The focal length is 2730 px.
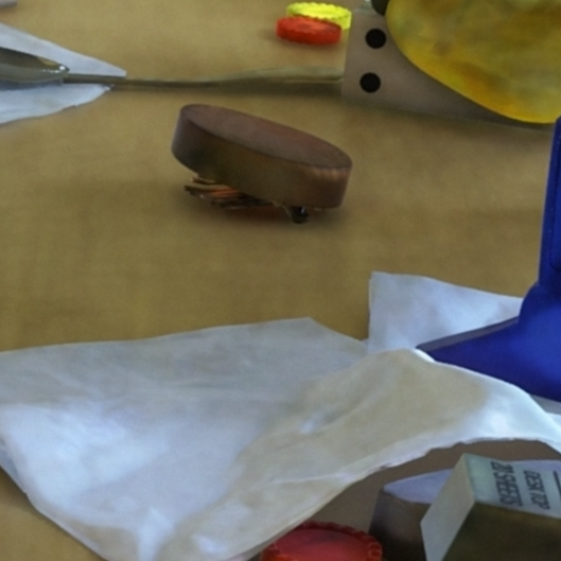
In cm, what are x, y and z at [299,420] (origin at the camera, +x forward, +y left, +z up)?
(81.2, -0.6, -4.1)

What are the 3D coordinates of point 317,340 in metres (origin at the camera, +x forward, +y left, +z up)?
(0.896, -0.012, -0.020)

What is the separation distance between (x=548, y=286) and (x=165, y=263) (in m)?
0.161

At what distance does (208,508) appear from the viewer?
75.7cm

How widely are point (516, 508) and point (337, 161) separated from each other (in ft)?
1.332

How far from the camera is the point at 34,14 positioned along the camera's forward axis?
1285 millimetres

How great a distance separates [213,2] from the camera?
1.343 m

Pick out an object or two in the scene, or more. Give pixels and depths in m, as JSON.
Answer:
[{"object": "white napkin", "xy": [164, 440], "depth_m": 0.803}, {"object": "spoon", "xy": [10, 62], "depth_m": 1.166}]

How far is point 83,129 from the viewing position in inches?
43.61

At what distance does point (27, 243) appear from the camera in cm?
96.5

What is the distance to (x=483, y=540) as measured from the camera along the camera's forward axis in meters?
0.633

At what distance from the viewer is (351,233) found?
1012mm

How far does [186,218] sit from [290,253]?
49mm

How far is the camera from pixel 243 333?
89.5 centimetres

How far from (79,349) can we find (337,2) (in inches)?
21.28
